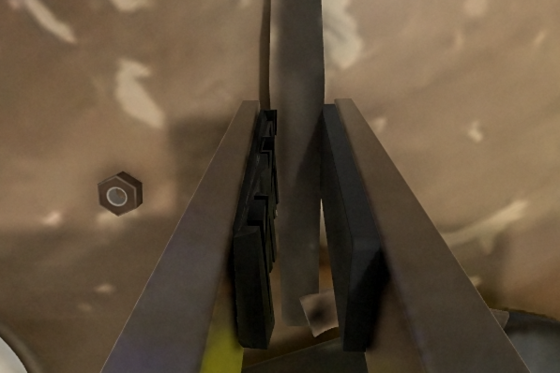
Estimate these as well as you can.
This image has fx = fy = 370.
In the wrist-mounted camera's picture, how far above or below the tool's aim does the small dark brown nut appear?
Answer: down by 2.1 centimeters
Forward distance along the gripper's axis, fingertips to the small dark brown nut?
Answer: ~1.2 centimeters
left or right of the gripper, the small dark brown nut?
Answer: left
